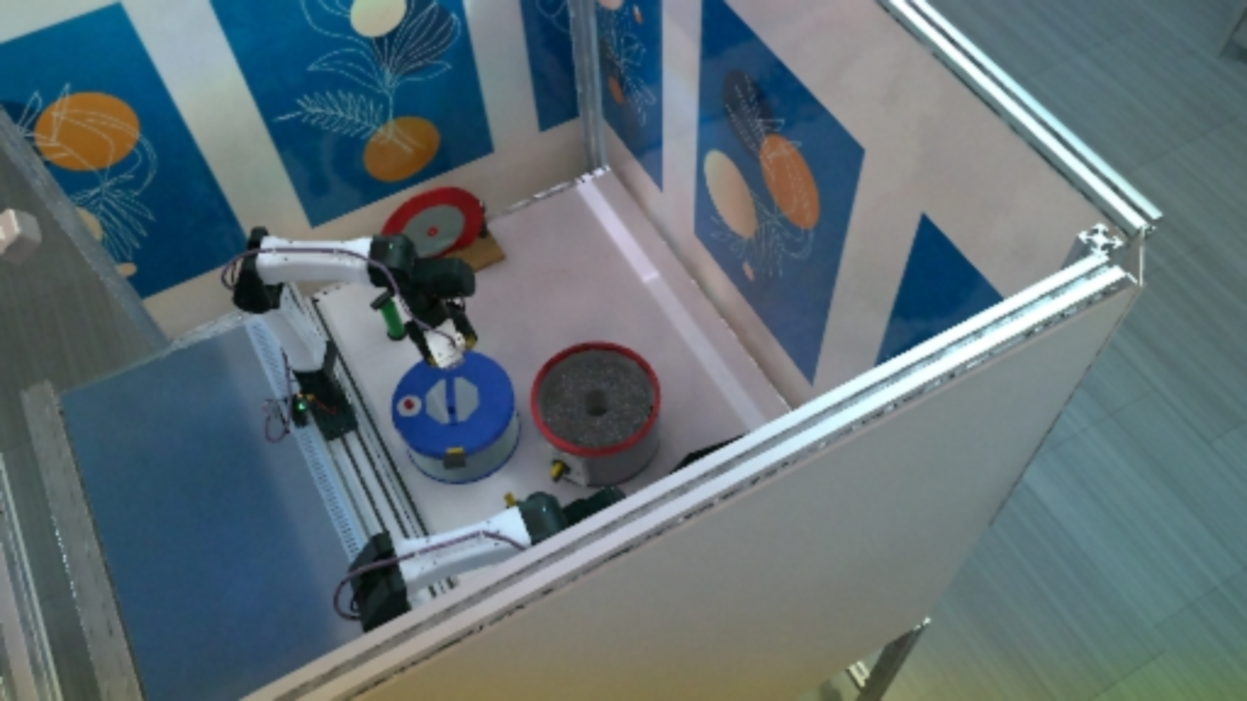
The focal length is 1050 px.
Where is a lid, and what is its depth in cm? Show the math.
Location: (485, 395)
Edges: (392, 415), (511, 392)
Size in pixels = sqrt((511 - 392)**2 + (415 - 392)**2) = 121 px
True size ~ 21.9 cm
Distance = focal length * true size / size in pixels = 1050 * 21.9 / 121 = 190.0 cm
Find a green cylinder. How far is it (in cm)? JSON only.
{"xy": [383, 307], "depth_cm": 208.6}
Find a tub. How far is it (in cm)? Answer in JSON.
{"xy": [471, 463], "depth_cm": 192.3}
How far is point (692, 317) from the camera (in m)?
2.165
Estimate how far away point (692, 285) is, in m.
2.209
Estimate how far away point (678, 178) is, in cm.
207.1
